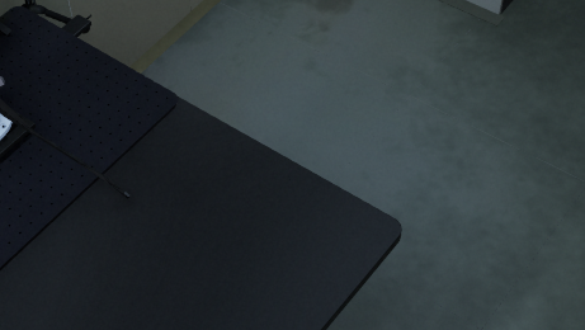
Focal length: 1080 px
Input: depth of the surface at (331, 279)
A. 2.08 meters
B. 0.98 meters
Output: A
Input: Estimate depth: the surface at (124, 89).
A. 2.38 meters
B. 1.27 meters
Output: A
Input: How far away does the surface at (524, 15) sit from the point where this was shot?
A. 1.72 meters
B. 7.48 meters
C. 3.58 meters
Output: C
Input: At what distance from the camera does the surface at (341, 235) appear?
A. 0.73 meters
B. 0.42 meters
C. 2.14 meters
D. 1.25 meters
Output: C
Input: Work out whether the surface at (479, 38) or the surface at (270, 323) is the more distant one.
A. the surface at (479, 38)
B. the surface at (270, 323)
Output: A
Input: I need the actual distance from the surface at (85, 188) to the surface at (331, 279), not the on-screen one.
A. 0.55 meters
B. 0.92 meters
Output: A
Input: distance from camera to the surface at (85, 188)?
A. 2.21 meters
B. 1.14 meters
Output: A
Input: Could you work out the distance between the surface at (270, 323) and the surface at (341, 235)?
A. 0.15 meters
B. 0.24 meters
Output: B
